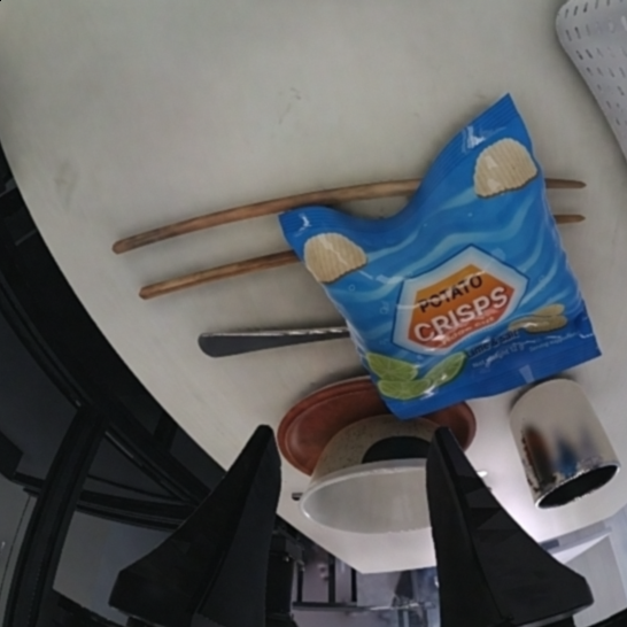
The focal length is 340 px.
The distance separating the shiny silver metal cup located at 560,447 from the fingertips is 15.0 cm.
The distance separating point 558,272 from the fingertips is 10.4 cm.
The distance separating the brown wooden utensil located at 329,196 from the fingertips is 10.0 cm.
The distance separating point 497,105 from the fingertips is 13.3 cm.
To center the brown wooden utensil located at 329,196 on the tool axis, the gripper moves 1.1 cm left and 7.2 cm up.
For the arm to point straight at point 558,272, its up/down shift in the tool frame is 5.3 cm up.
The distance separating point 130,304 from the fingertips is 16.0 cm.
